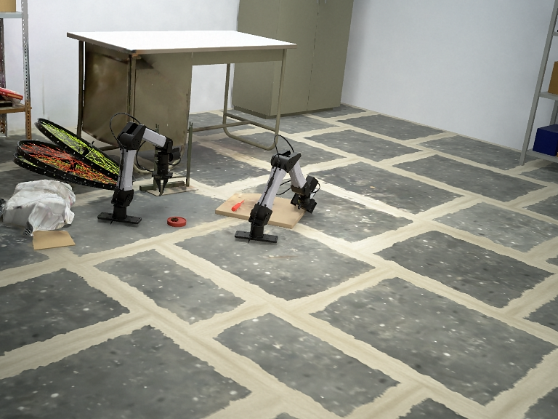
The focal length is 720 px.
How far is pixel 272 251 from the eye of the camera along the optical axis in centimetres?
325.8

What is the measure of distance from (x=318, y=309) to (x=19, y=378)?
112.3 centimetres

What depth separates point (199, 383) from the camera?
7.298ft

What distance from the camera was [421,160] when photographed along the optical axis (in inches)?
198.55

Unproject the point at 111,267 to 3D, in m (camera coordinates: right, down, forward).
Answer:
(-0.688, 0.237, 2.938)

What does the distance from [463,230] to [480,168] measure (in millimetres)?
1357

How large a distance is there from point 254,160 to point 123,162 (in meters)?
1.43

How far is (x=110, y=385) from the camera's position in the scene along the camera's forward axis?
2171mm

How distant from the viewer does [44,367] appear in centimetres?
222.3

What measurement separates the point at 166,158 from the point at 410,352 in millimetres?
1622

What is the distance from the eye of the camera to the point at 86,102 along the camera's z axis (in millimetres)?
4164

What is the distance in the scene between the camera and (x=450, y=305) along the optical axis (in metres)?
2.91

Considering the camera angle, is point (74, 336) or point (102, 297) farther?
point (102, 297)

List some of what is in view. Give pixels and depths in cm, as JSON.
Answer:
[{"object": "orange spoked wheel", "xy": [66, 174], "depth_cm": 338.3}, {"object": "crumpled white sheet material", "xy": [28, 200], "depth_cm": 325.2}, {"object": "black bicycle wheel", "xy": [61, 129], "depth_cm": 386.8}, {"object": "dark green metal stand", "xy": [178, 188], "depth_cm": 394.1}, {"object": "tan cardboard sheet", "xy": [41, 243], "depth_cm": 308.1}]

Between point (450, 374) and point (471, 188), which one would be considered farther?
point (471, 188)

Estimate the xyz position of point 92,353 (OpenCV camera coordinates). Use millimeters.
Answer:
(-606, 467, 2326)

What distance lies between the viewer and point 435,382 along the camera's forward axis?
7.746 ft

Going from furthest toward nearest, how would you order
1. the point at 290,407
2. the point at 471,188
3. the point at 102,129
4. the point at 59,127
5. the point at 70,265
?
the point at 471,188 > the point at 102,129 > the point at 59,127 > the point at 70,265 > the point at 290,407
